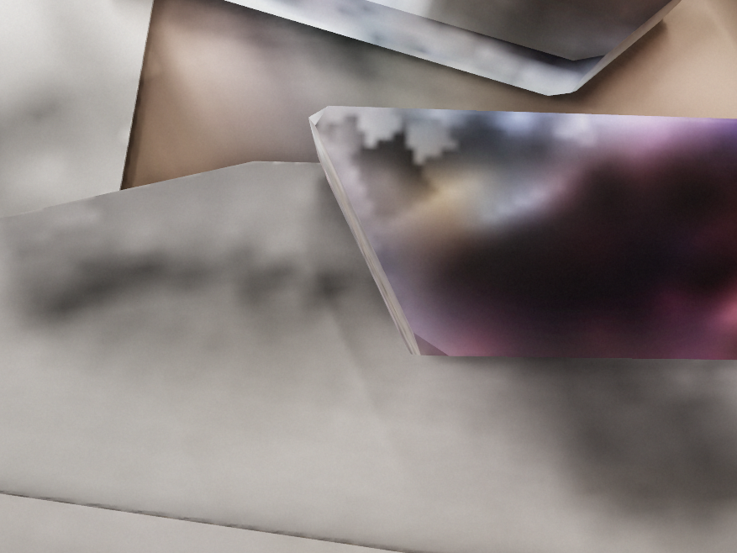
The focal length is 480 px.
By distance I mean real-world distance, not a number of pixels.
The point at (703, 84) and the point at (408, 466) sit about 0.140m from each other.
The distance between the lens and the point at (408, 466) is 0.125m.
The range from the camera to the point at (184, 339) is 0.129m.
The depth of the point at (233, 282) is 0.132m.
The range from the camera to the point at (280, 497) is 0.124m.
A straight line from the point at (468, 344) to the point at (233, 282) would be 0.069m long.
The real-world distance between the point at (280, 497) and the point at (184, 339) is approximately 0.049m.
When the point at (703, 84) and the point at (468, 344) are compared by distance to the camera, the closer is the point at (468, 344).
